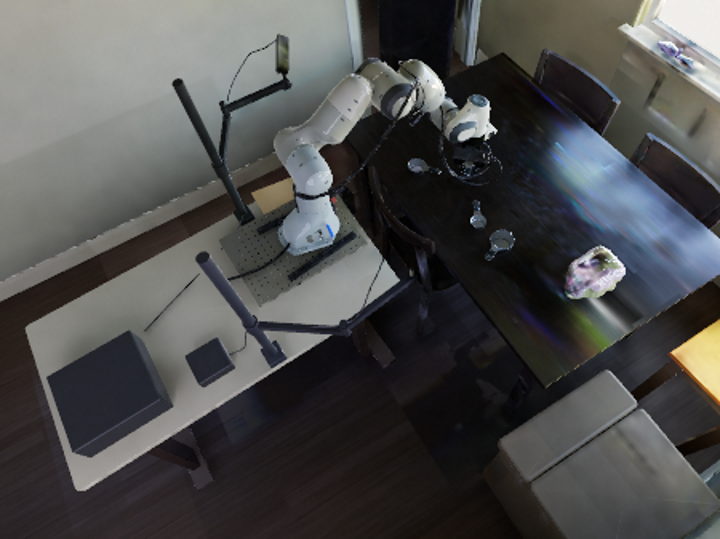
Query: Could you estimate how much farther the surface at column 292, row 419 is from the camera than the surface at column 328, row 258, in m? A rough figure will do.
Result: 0.6m.
Query: Estimate how far from the lens the flat tan sheet at column 282, row 194 is. (in m) A rough figure will do.
Result: 2.0m.
Query: Compared with the surface at column 544, row 421, is the chair at column 410, row 255 closer to the camera? Answer yes or no.
Result: No.
Query: depth check: the surface at column 263, row 504 beyond the surface at column 628, row 261? Answer yes or no.
Result: Yes.
Query: Which of the two, the surface at column 501, row 346 or the surface at column 596, row 160, is further from the camera?
Result: The surface at column 501, row 346.
Query: How far is the flat tan sheet at column 282, row 194 away from the chair at column 410, row 255, in m? A rough figure will do.
Result: 0.6m.
Query: Based on this photo, what's the distance between the surface at column 628, row 261 and the surface at column 292, row 419, in m? A rough figure will do.
Result: 1.6m.
